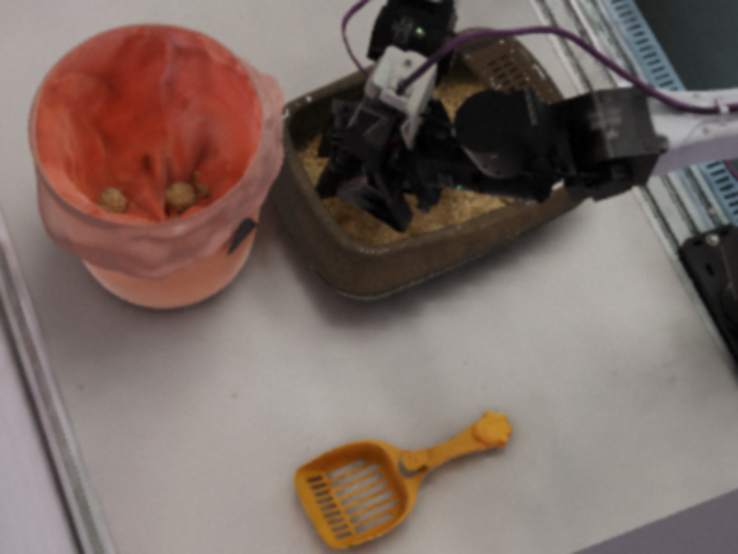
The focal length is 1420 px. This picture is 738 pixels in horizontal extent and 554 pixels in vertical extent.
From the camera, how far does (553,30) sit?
110.6cm

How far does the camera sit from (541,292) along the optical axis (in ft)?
5.38

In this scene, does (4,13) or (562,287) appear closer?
(562,287)

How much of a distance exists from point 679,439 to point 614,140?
1.688 feet

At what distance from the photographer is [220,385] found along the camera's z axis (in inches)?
61.97

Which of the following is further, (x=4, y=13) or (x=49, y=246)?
(x=4, y=13)

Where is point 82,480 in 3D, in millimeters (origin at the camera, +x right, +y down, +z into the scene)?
(-310, 220, 1534)

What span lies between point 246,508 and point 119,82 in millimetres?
480

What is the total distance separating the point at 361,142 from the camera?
1.45m

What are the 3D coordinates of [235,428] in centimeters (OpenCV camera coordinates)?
(-14.6, 16.6, 155.5)

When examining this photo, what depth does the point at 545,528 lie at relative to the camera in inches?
60.07

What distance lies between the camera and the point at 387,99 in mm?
1157

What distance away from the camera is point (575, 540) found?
1.52m

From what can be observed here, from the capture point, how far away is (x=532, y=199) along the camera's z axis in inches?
47.66

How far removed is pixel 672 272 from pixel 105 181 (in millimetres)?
663

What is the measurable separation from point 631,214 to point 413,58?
57.1 centimetres

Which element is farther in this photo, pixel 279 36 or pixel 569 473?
pixel 279 36
